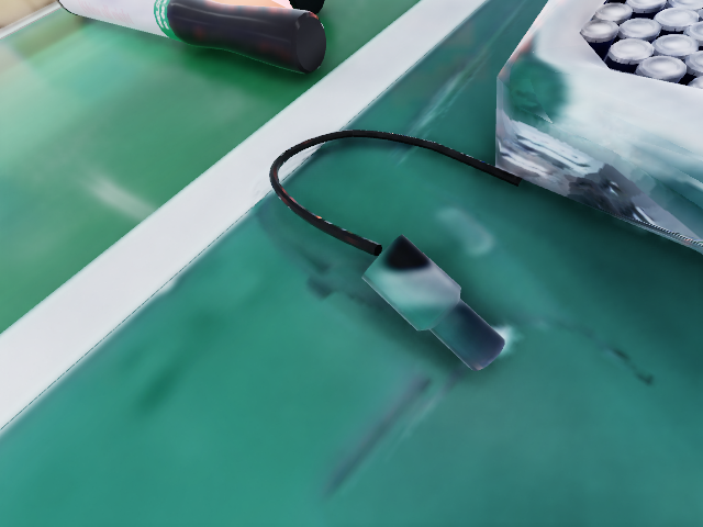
the camera and the charging cable at [448, 313] less than 1.5 inches apart? No.
Give the depth of pixel [471, 254] relative to the camera. No need to be exact. Approx. 4 inches.
Please report the distance between the lens and pixel [533, 457]. No need to be exact. Approx. 3 inches.
In this picture, how far from the camera is pixel [470, 30]? No need to be exact. Approx. 7 inches.
Any idea how far pixel [266, 403] is from pixel [533, 457]? No need to be exact. Approx. 3 inches.
How much distance lies between pixel [160, 493] and pixel [653, 384], point to point? No need to be exact. Approx. 6 inches.
